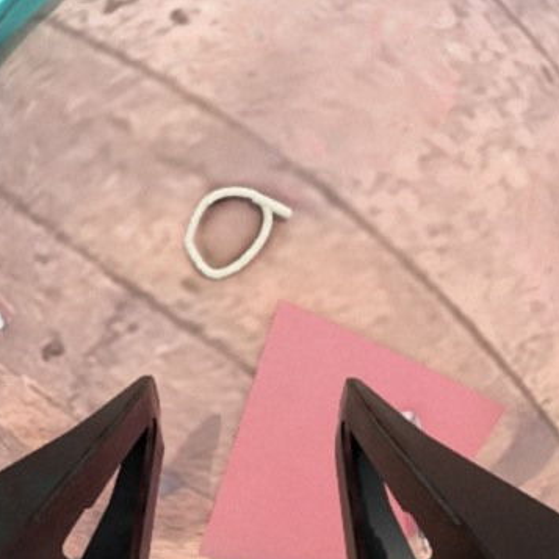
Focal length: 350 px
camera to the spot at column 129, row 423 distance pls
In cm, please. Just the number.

6.6

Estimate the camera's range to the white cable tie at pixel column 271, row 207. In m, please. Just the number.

0.170

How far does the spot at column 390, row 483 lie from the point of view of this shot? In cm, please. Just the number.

5.5

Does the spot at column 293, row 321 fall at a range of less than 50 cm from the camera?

yes

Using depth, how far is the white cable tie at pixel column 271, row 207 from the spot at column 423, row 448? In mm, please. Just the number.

136

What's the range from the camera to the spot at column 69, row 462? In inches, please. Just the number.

1.8

